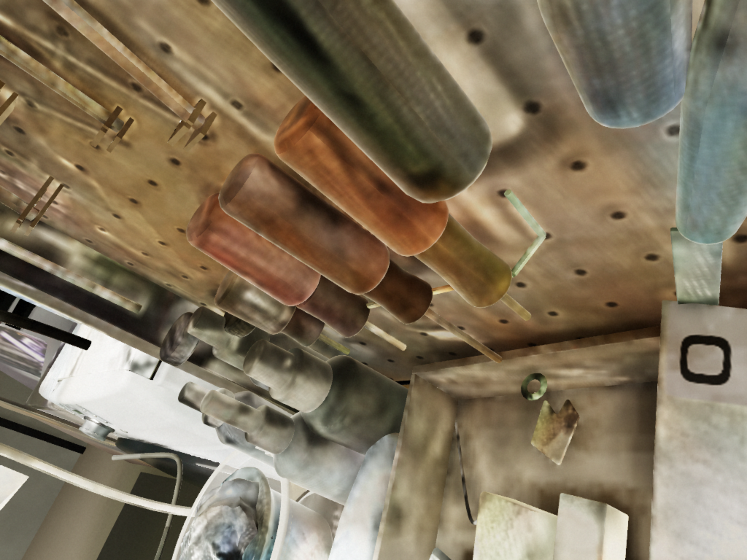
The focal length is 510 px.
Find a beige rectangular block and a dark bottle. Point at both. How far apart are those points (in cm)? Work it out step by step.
Beige rectangular block: at (513, 533), depth: about 20.3 cm
Dark bottle: at (351, 389), depth: about 28.0 cm
Gap across the image: about 7.9 cm
Depth gap = 28.0 - 20.3 = 7.7 cm
Distance = sqrt(gap across the image^2 + depth gap^2) = sqrt(7.9^2 + 7.7^2) = 11.0 cm
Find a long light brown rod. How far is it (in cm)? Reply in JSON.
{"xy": [112, 47], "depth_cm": 14.9}
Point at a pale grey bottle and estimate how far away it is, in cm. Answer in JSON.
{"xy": [300, 464], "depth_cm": 28.1}
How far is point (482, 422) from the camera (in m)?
0.29
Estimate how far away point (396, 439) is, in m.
0.29
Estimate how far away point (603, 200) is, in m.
0.16
